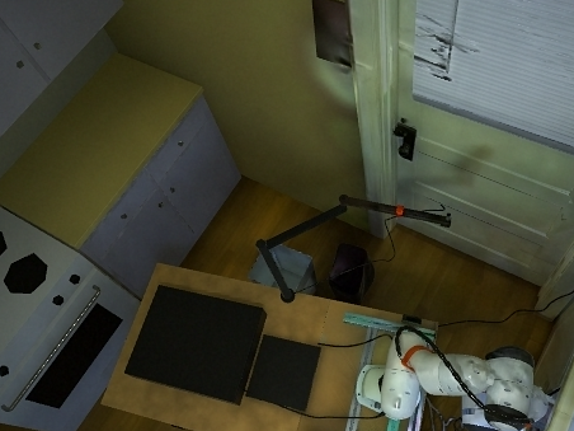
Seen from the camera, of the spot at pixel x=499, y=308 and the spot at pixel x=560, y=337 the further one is the spot at pixel x=499, y=308.
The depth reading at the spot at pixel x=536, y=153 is 201 centimetres.
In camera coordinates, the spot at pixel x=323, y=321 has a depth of 212 centimetres.
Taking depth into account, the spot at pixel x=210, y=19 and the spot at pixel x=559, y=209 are 163 centimetres apart.
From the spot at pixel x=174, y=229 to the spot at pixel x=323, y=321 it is 126 centimetres.
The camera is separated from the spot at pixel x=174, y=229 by 306 centimetres.
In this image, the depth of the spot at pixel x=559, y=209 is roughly 221 centimetres.
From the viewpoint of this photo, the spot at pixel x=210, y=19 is 222 centimetres away.
